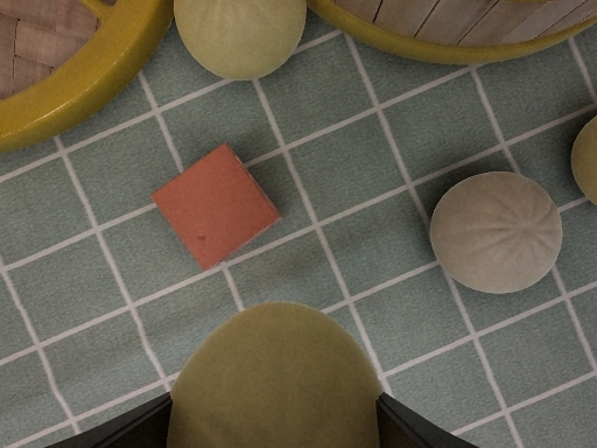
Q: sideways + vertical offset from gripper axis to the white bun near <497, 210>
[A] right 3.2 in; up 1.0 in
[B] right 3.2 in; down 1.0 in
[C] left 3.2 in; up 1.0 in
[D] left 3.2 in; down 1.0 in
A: [A] right 3.2 in; up 1.0 in
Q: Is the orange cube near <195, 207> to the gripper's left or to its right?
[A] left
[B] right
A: [A] left
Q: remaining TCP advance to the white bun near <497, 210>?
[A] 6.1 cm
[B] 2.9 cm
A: [A] 6.1 cm
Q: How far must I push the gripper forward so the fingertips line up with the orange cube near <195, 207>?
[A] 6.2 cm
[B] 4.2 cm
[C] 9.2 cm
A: [A] 6.2 cm
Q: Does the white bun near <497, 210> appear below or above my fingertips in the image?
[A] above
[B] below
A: [A] above
